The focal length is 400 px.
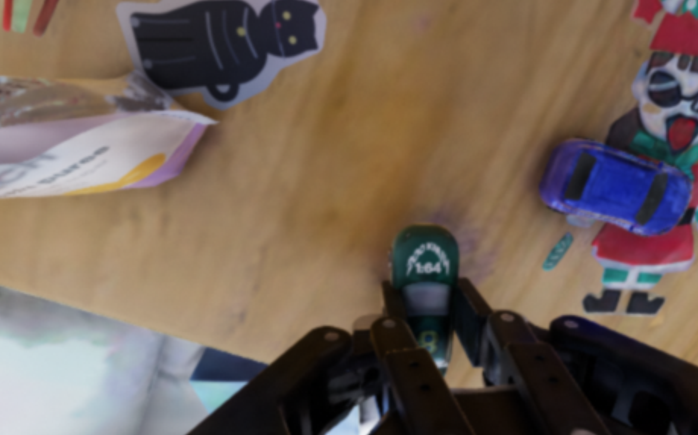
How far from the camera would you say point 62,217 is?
0.18 meters

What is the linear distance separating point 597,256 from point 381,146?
0.12 meters

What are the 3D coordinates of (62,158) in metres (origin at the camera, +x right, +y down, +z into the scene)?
(-0.066, -0.012, 0.105)

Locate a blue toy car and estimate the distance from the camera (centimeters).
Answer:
(647,205), 16.1 centimeters

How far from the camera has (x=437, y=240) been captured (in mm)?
150

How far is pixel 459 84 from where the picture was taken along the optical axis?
0.561 ft

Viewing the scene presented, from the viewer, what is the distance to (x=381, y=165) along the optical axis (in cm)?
17.8

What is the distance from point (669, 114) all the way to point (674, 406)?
0.15 m

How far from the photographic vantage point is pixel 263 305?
192 mm

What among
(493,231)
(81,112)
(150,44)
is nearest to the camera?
(81,112)

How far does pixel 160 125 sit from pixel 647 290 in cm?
23.3

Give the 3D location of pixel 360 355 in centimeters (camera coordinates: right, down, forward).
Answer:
(0.4, 4.2, 11.6)

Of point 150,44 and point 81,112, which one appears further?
point 150,44

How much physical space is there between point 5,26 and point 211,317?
12.9cm

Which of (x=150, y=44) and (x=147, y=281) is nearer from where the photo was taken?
(x=150, y=44)

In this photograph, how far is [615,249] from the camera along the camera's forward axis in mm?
190

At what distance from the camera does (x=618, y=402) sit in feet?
0.33

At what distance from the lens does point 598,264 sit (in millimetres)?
192
